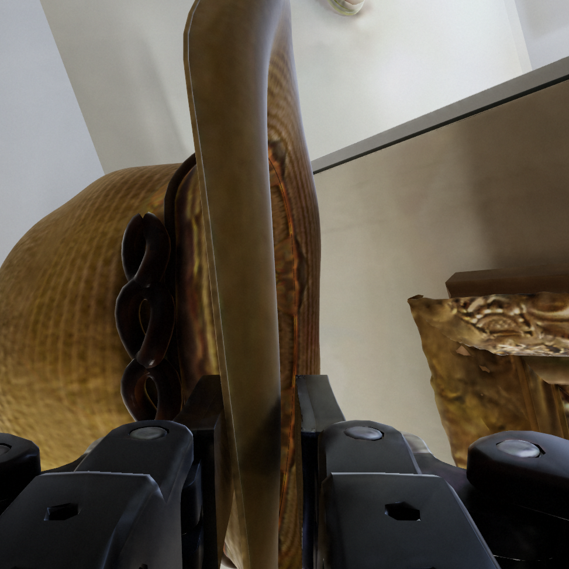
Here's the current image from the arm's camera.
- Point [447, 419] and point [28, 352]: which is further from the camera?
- When point [447, 419] and point [28, 352] are compared by camera distance, the farther is point [447, 419].
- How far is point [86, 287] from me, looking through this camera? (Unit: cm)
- Along the camera's viewing axis, point [86, 287] is 17.8 centimetres out.
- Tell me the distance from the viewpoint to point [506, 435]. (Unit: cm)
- Looking through the camera, point [506, 435] is about 7.4 centimetres away.
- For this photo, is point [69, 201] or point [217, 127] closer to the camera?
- Between point [69, 201] and point [217, 127], the one more in the foreground is point [217, 127].
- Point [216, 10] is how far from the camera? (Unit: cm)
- Along the camera's viewing axis, point [216, 10] is 13.8 centimetres out.
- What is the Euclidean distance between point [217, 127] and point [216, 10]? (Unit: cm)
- The 3D distance between point [217, 127] and point [216, 10] comes to 4.2 centimetres.
